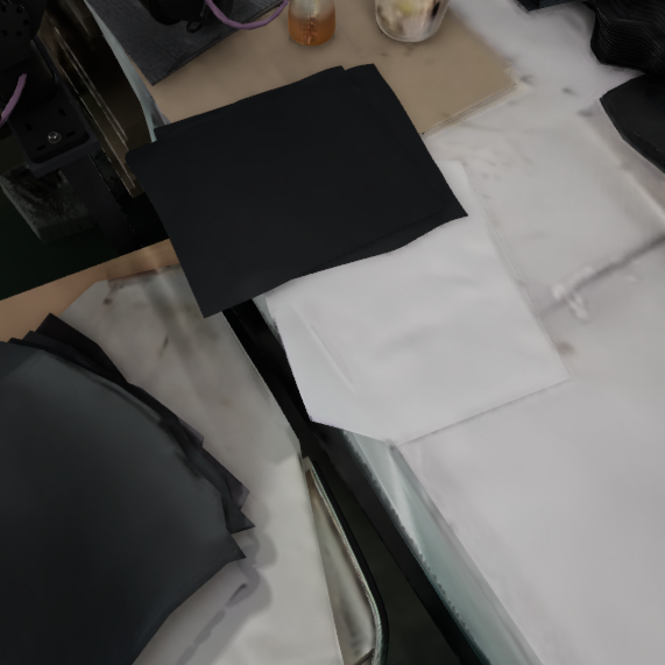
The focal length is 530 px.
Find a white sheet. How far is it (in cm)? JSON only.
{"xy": [459, 358], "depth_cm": 57.2}
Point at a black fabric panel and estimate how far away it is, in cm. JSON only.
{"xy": [268, 175], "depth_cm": 67.0}
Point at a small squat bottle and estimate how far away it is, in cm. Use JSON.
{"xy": [304, 23], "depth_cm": 72.5}
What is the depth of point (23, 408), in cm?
64.0
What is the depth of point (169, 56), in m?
0.756
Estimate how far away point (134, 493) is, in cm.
60.7
